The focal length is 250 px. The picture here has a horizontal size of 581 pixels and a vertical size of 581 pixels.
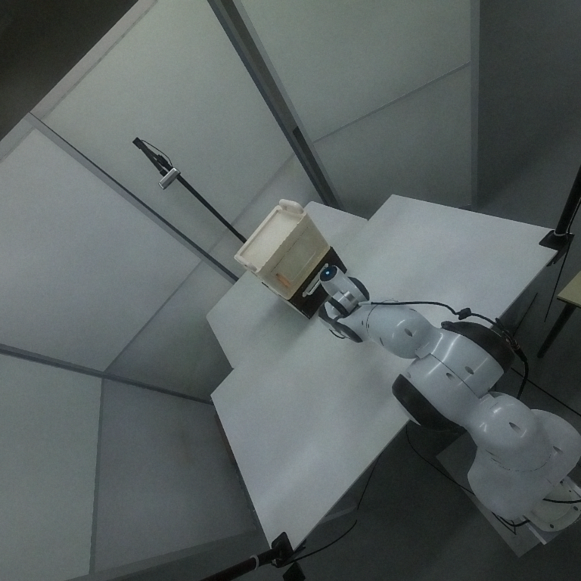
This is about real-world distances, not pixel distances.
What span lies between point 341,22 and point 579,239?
1839 millimetres

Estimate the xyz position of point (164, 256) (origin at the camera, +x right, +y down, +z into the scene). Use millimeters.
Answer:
(-779, -213, 1521)

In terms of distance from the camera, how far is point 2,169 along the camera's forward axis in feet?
3.354

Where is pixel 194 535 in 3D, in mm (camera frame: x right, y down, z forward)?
(-494, 1258, 1260)

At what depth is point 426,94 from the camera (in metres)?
1.359

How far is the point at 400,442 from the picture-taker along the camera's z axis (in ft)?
4.840

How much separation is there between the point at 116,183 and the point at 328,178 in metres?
1.389

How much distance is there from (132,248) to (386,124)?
169.4 cm

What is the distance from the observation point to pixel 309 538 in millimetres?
1477

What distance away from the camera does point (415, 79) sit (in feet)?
4.303

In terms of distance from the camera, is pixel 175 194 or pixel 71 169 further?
pixel 175 194

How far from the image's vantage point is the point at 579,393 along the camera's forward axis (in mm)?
1201

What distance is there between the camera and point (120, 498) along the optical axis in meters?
1.151

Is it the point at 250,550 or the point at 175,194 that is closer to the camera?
the point at 175,194

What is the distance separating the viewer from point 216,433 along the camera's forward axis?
1990 mm

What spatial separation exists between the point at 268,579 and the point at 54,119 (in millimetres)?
2661

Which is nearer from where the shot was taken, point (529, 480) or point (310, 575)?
point (529, 480)
